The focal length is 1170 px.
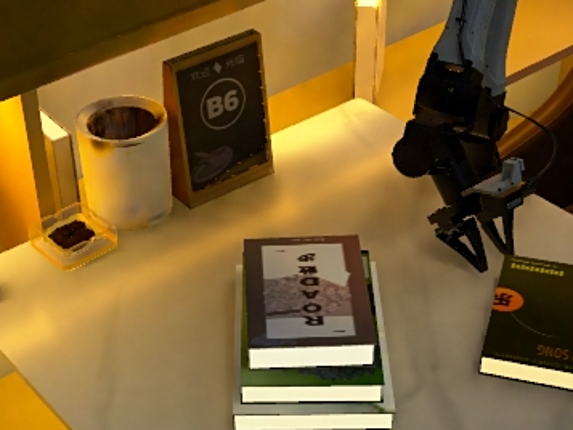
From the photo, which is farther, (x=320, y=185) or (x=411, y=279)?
(x=320, y=185)

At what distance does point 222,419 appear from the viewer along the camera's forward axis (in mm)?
1398

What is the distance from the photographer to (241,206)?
1766mm

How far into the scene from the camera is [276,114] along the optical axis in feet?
7.276

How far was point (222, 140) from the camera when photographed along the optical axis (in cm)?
175.3

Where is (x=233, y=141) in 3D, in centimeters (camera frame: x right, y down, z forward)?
(-8.0, -11.0, 176.8)

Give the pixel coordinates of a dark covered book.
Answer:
[554, 340]

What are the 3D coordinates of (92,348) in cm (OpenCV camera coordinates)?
(-25.3, 17.5, 150.3)

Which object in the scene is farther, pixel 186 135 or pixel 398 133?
pixel 398 133

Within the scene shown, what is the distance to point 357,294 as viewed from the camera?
1.439 meters

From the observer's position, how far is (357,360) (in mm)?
1378

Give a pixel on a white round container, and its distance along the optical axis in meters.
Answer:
[108, 127], 1.732 meters

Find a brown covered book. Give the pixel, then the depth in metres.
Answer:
(321, 310), 1.414 metres

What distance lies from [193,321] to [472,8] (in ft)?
1.817

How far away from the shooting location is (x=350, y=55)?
7.791ft

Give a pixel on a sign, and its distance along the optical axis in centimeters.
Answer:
(207, 77), 169.4 centimeters

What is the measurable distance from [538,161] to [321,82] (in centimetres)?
44.6

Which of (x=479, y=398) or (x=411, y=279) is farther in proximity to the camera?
(x=411, y=279)

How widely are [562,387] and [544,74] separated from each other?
1.559 meters

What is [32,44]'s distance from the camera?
5.124ft

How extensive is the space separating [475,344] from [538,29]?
3.796ft
